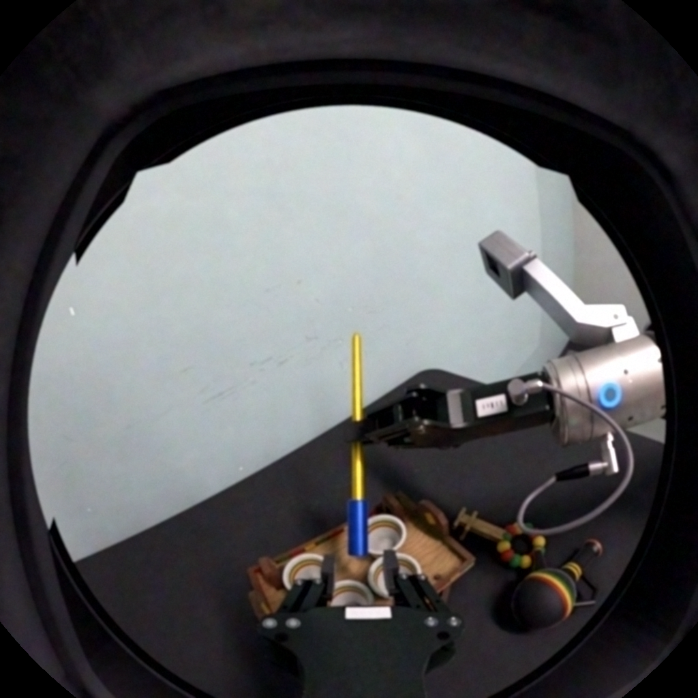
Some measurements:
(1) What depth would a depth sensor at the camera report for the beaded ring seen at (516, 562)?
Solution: Approx. 24.7cm.
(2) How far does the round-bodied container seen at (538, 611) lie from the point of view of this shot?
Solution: Approx. 16.3cm.
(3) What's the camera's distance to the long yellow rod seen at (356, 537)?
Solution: Approx. 18.1cm.
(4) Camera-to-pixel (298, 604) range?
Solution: Approx. 12.7cm.
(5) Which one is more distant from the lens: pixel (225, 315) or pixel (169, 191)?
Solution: Pixel (225, 315).
